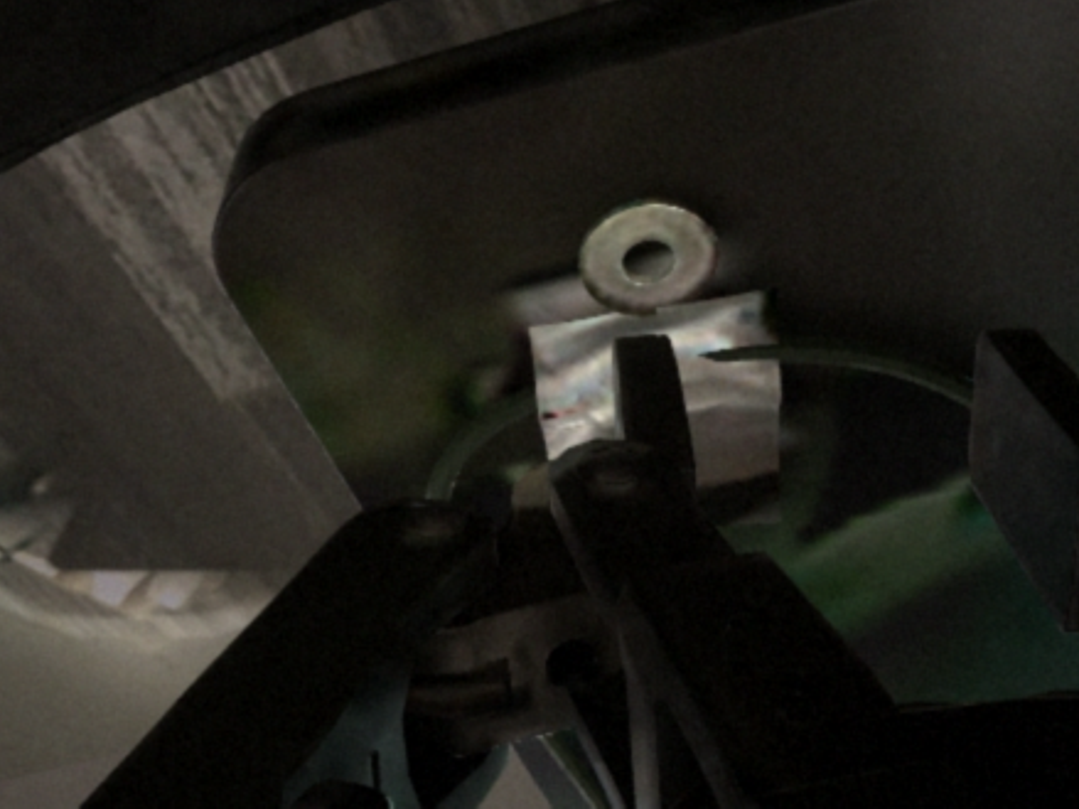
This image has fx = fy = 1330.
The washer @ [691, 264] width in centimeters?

approximately 2.2 cm

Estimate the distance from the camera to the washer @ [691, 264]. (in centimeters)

approximately 20.2 cm

